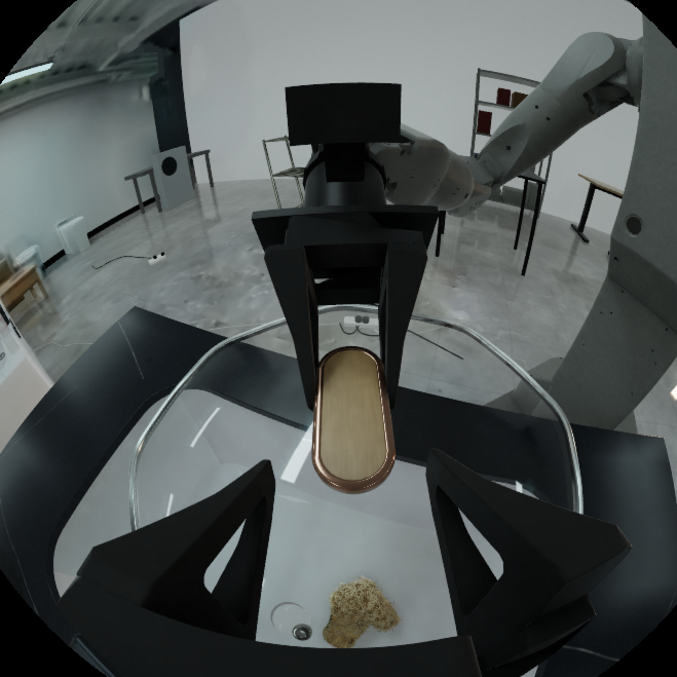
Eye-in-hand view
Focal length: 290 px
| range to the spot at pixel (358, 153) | 0.123 m |
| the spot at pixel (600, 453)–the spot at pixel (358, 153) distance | 0.344 m |
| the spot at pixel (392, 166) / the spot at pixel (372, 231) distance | 0.122 m |
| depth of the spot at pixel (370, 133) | 0.090 m |
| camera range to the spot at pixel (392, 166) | 0.219 m |
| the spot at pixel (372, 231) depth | 0.143 m |
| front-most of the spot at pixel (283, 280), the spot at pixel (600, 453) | The spot at pixel (283, 280) |
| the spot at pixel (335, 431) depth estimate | 0.119 m |
